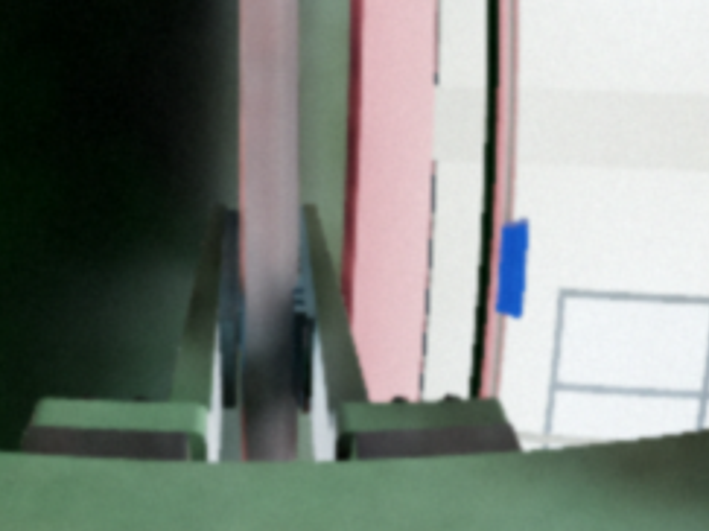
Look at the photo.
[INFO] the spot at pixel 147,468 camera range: 0.093 metres
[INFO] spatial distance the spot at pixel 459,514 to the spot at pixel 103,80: 0.258 metres
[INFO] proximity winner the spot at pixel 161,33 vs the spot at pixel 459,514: The spot at pixel 459,514
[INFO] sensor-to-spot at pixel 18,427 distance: 0.262 metres
